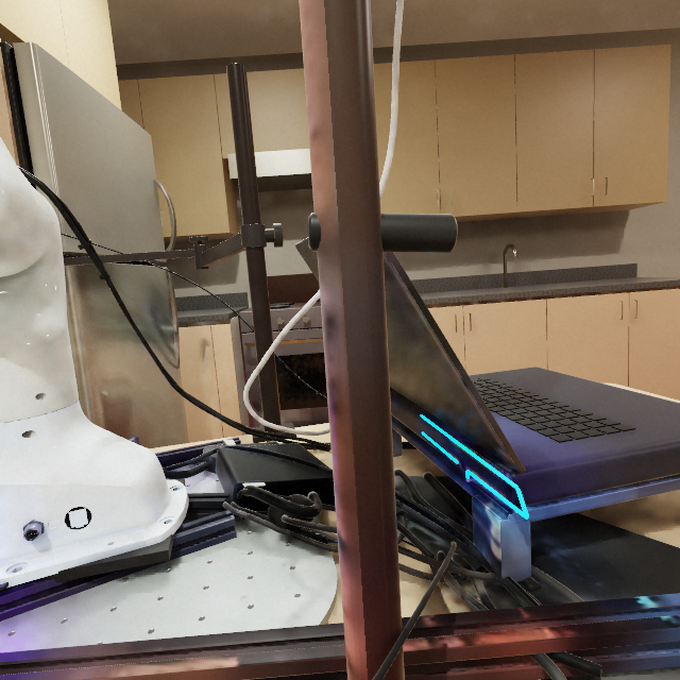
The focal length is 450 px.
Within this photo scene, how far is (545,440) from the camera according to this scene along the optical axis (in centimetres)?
45.9

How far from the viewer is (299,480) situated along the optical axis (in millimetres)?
553

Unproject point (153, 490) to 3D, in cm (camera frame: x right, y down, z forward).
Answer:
(-20.0, 16.1, 48.6)

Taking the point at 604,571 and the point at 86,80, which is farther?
the point at 86,80

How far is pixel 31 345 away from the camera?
1.431 feet

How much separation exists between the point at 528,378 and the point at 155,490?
0.56 metres

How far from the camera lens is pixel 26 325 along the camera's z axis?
44.1 cm

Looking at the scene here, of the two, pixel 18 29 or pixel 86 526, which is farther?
pixel 18 29

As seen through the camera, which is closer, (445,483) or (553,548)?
(553,548)

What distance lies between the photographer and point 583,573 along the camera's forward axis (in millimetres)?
413

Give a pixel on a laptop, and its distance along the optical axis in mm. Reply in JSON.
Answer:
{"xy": [541, 431], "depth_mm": 479}

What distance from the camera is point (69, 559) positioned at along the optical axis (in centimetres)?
42.6

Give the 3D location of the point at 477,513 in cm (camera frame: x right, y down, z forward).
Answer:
(13.0, 16.4, 43.0)

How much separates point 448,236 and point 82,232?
1.499 feet

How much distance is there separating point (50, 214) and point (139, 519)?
332mm

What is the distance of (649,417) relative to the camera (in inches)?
19.84

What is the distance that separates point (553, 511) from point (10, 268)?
21.33 inches

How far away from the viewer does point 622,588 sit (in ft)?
1.28
